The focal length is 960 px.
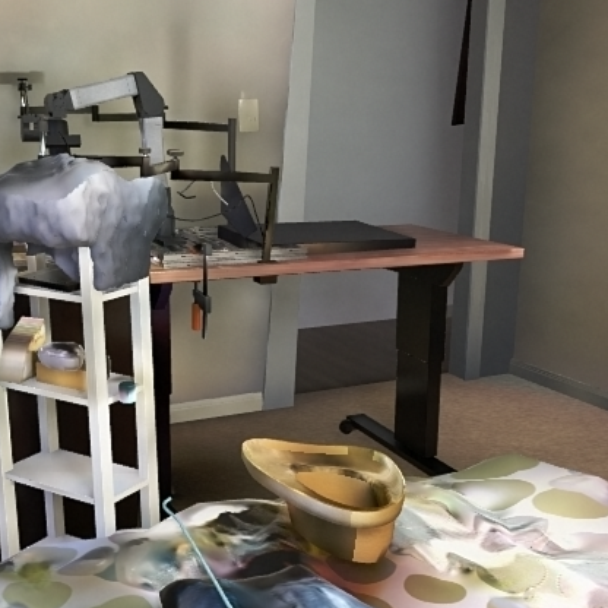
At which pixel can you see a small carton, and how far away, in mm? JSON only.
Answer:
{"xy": [24, 360], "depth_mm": 2035}

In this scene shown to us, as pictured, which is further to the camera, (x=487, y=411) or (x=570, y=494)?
(x=487, y=411)

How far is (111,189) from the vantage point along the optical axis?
1.819 meters

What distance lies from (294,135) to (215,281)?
0.615 meters

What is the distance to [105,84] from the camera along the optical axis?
2543 millimetres

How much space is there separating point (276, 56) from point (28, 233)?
1.894 metres

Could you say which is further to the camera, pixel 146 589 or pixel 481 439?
pixel 481 439

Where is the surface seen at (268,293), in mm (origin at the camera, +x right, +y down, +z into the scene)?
(-137, -42, 3657)

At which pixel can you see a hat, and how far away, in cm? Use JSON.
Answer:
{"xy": [317, 478], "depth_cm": 183.2}

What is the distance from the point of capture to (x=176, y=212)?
3.408 m

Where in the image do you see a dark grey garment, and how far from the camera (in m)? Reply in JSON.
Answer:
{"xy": [72, 202], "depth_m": 1.747}

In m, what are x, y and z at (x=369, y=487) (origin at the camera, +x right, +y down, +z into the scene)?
(0.120, 0.341, 1.793)

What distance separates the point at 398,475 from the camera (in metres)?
1.770

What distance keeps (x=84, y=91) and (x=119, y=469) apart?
1.026 metres

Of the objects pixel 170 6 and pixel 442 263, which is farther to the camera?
pixel 170 6

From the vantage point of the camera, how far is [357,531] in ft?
5.448

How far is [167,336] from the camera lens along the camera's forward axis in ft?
8.547

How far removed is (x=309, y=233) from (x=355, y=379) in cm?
142.2

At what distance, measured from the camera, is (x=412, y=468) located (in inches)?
125.68

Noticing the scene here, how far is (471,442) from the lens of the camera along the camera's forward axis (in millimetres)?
3458
